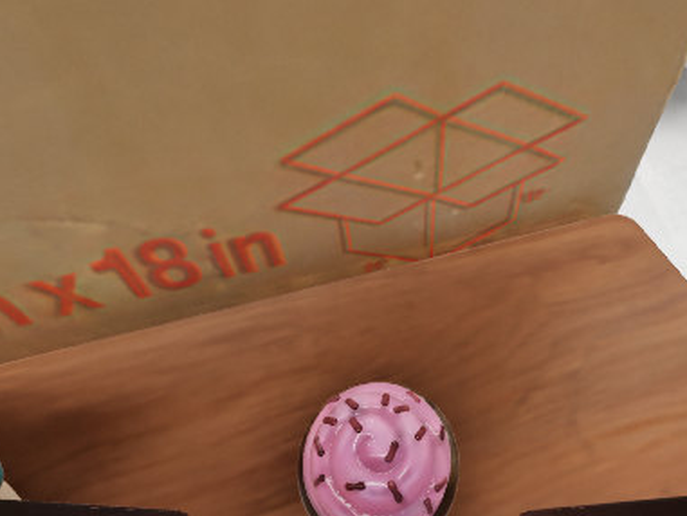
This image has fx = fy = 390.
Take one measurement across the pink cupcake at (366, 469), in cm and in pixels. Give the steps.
Real span ≈ 4.9 cm
Opposite edges: (297, 469), (459, 469)
Span in pixels = 459 − 297 = 162 px
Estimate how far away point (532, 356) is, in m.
0.171
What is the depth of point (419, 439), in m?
0.106
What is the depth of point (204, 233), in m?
0.187
